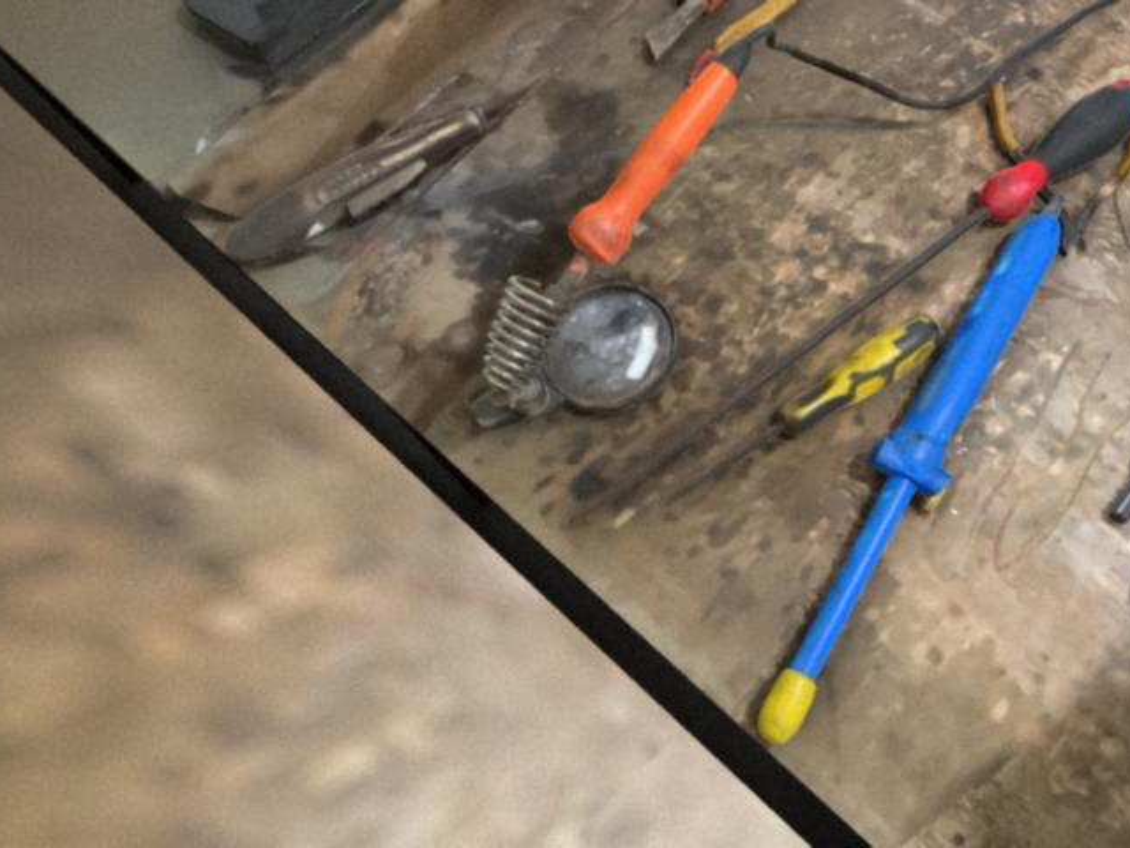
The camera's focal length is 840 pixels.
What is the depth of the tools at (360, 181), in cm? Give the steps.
Actual size ≈ 18.4 cm
Edge pixels: (226, 249), (485, 119)
Size in pixels = √((485 − 226)² + (249 − 119)²) = 290 px
Depth = focal length × actual size / size in pixels = 840 × 18.4 / 290 = 53.3 cm
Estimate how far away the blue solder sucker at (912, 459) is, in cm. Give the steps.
Actual size ≈ 31.8 cm
Edge pixels: (771, 742), (1035, 215)
Size in pixels = √((1035 − 771)² + (742 − 215)²) = 589 px
Depth = focal length × actual size / size in pixels = 840 × 31.8 / 589 = 45.4 cm
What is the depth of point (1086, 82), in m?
0.522
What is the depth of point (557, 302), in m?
0.399
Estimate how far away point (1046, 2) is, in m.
0.543
